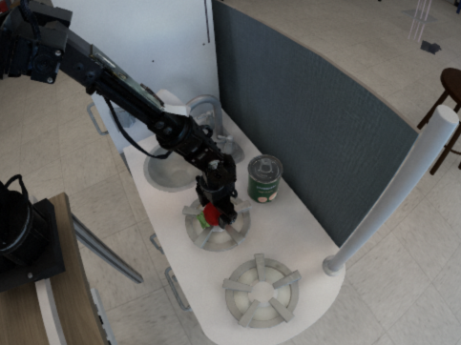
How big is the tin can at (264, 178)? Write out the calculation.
True size ≈ 10.3 cm
Edge pixels: (264, 154), (264, 203)
Apparent size = 203 - 154 = 49 px
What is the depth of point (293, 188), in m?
0.59
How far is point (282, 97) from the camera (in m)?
0.48
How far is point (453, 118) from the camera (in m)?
0.15
